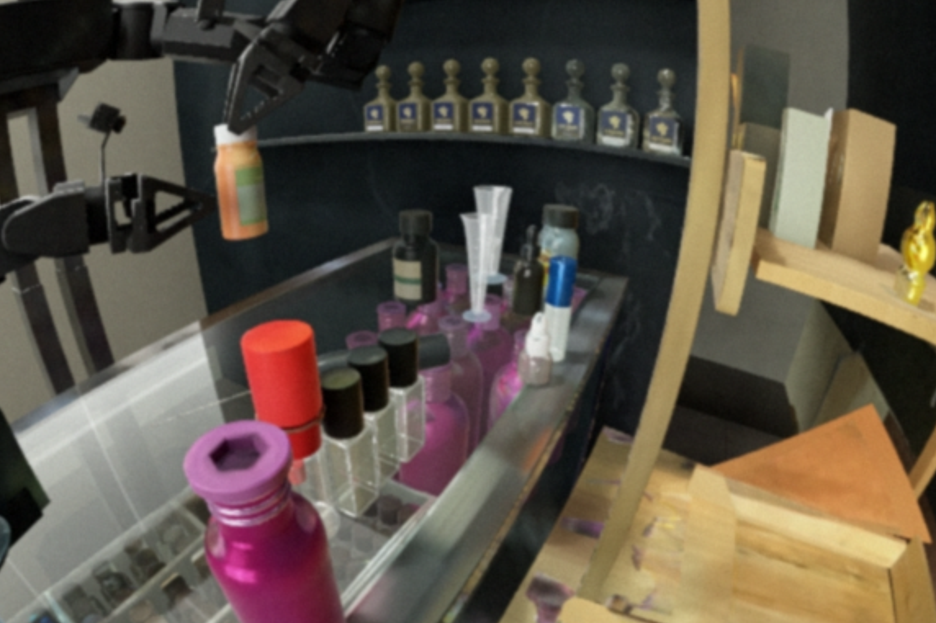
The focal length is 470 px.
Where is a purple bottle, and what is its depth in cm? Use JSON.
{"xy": [280, 532], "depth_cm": 14.7}
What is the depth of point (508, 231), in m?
1.092
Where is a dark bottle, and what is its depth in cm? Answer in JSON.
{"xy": [423, 277], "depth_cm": 52.0}
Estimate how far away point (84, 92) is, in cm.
117.2
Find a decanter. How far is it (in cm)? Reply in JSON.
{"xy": [447, 115], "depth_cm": 91.5}
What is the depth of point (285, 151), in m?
1.342
